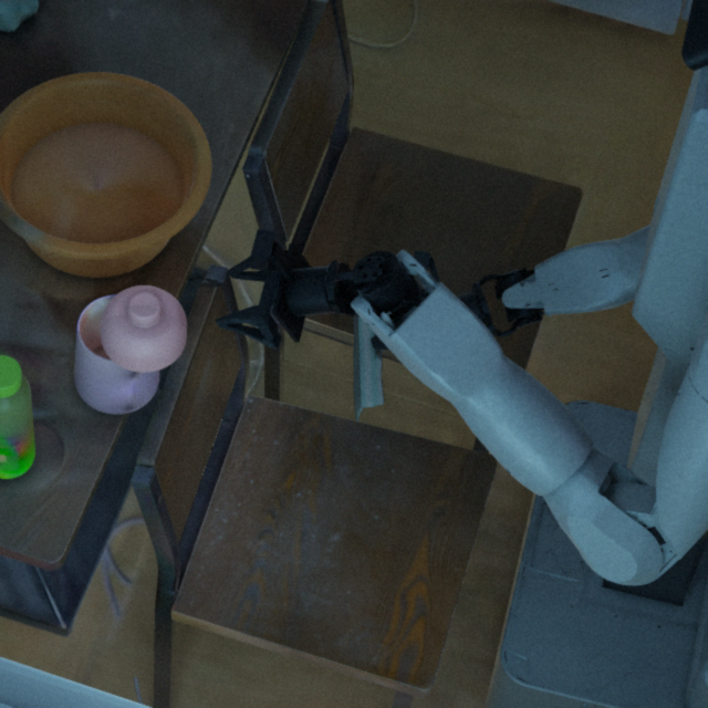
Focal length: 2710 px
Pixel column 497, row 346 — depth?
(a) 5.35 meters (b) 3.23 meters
(b) 3.23 meters
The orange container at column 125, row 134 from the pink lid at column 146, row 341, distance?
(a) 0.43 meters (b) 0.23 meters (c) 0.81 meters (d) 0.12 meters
(a) 0.43 meters
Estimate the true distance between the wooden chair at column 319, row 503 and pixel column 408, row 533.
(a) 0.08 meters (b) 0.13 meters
(b) 0.13 meters
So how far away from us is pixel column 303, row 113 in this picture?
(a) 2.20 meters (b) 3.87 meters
(b) 3.87 meters
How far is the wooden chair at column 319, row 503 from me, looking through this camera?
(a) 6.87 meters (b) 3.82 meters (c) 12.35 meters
(b) 3.82 meters
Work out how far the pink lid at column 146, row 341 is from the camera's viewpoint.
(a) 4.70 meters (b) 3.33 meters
(b) 3.33 meters
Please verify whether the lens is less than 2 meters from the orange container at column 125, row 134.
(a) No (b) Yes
(a) No
